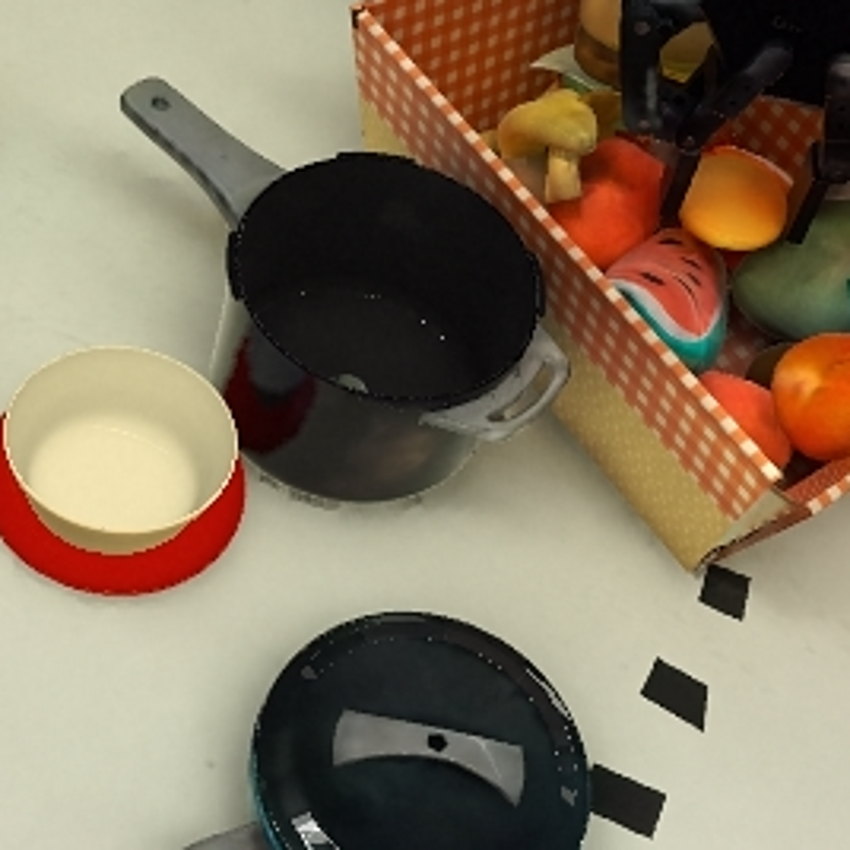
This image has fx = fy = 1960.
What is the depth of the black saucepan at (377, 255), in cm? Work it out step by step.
Physical span ≈ 11.4 cm
Edge pixels: (222, 306), (501, 215)
Apparent span = √((501 - 222)² + (306 - 215)²) = 293 px
Distance from the camera = focal length × physical span / apparent span = 1960 × 11.4 / 293 = 76.3 cm
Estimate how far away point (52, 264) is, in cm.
78.3
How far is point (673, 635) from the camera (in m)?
0.731
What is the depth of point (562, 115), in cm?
78.3
